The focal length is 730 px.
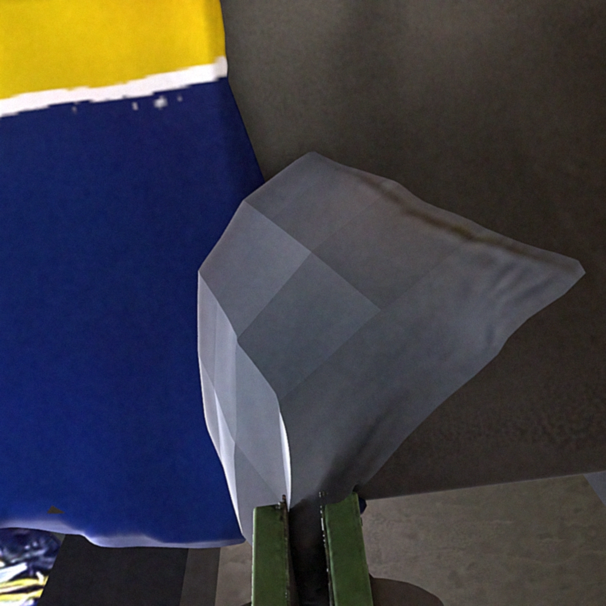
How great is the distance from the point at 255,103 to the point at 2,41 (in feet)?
0.381

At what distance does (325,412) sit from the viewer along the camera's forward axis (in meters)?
0.179

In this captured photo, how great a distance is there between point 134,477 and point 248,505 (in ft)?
0.573

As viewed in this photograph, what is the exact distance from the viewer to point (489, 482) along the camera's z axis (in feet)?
1.371

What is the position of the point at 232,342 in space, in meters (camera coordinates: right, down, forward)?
(-0.025, 0.014, 0.254)

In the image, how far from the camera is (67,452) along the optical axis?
399mm

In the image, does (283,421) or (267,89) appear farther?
(267,89)

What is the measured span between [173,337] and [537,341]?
193 millimetres

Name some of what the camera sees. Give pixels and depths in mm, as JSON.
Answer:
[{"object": "grey cloth", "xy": [351, 368], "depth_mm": 189}]

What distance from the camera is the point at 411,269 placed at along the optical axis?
0.685 feet

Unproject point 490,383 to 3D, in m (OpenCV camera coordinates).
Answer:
(0.102, 0.044, 0.395)

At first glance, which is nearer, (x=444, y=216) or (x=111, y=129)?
(x=444, y=216)

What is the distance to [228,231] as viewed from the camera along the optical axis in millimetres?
319

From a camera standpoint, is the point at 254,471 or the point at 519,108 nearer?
the point at 254,471

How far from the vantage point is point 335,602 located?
124 millimetres

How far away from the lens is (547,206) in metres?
0.361

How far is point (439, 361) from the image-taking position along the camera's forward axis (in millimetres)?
171

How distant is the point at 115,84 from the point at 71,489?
0.222 meters
